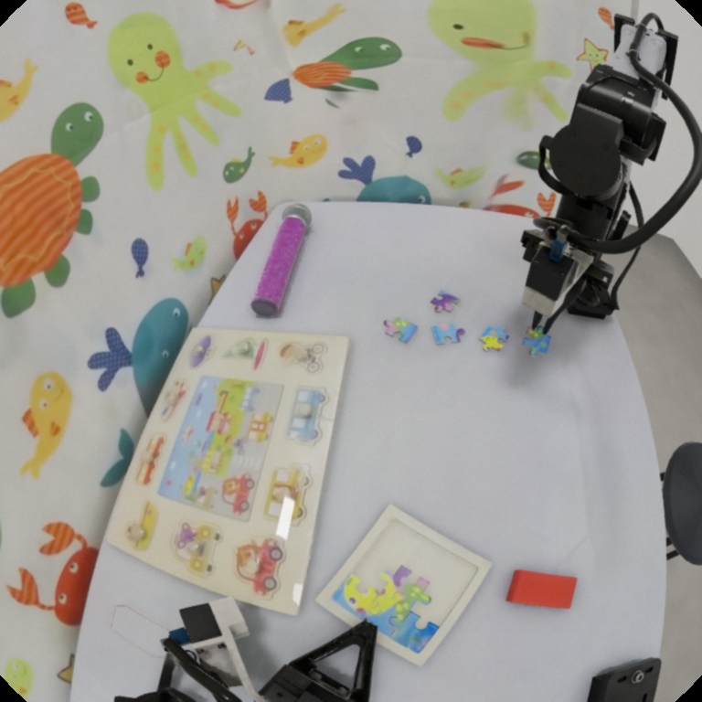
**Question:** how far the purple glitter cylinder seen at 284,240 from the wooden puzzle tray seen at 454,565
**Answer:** Roughly 44.9 cm in a straight line.

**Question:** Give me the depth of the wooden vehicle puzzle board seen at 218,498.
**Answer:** The camera is 26.5 cm from the wooden vehicle puzzle board seen at 218,498.

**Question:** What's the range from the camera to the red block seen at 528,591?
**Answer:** Around 19.2 cm.

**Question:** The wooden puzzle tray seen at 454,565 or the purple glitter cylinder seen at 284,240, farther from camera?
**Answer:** The purple glitter cylinder sits farther back.

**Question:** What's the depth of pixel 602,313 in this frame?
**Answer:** 35.6 cm, roughly.

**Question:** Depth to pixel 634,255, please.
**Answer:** Roughly 31.7 cm from the viewpoint.

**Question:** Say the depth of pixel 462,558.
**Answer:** Somewhere near 23.0 cm.

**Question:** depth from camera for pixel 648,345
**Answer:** 118.6 cm.

